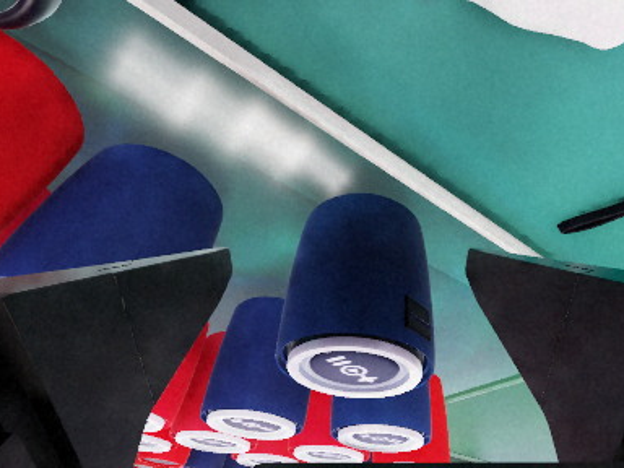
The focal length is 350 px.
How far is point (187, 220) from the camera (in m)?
0.192
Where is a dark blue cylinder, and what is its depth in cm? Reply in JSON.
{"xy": [371, 312], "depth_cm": 16.0}
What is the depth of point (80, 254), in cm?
14.8
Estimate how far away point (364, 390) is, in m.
0.204
